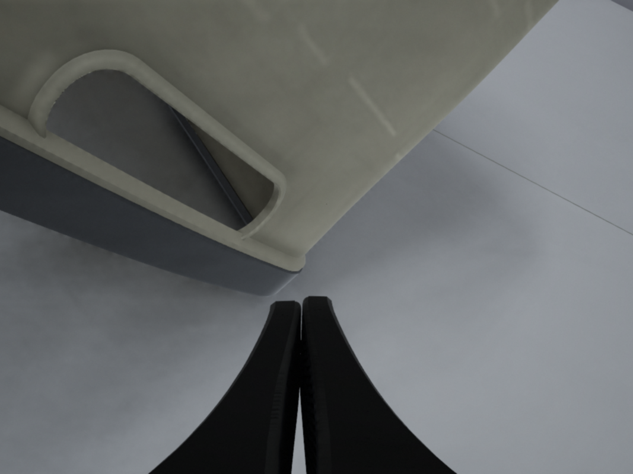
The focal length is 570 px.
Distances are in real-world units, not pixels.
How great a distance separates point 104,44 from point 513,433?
234 millimetres

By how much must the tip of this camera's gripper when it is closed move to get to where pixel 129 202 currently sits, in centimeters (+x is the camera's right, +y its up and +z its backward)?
(-4.4, 3.1, -0.5)

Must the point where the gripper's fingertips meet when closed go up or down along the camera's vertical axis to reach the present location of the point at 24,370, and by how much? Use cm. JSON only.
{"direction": "down", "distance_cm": 2.6}

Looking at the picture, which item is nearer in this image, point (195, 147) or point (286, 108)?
point (286, 108)

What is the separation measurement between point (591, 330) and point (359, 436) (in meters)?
0.285

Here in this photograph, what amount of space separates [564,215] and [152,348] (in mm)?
301

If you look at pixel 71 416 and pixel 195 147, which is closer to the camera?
pixel 71 416

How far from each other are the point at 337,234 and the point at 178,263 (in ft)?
0.476

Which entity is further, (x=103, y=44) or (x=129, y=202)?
(x=129, y=202)

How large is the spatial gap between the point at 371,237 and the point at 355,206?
2.4cm

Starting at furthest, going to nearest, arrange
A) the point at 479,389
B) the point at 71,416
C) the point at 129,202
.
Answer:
the point at 479,389, the point at 71,416, the point at 129,202

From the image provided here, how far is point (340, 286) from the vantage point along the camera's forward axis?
28.5 centimetres

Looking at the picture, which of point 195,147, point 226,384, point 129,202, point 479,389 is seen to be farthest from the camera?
point 195,147

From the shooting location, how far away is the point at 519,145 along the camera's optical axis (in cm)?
45.1

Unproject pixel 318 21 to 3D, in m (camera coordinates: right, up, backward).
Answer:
(0.001, 0.055, -0.145)

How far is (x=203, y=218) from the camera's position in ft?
0.563

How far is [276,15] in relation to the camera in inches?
5.35

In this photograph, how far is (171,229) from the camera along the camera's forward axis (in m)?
0.161

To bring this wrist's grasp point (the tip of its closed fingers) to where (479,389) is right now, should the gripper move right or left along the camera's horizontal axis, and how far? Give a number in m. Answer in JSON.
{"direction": "right", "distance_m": 0.080}

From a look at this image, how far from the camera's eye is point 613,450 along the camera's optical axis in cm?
27.4

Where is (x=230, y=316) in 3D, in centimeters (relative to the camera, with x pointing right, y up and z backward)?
(-3.8, -3.5, -25.1)

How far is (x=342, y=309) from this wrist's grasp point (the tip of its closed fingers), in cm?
13.7

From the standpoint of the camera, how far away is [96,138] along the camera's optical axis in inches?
11.72

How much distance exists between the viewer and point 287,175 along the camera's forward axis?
0.185m

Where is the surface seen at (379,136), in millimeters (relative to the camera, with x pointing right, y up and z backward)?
(22, 35, -202)

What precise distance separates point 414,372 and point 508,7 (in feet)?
0.519

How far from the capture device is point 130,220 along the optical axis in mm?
149
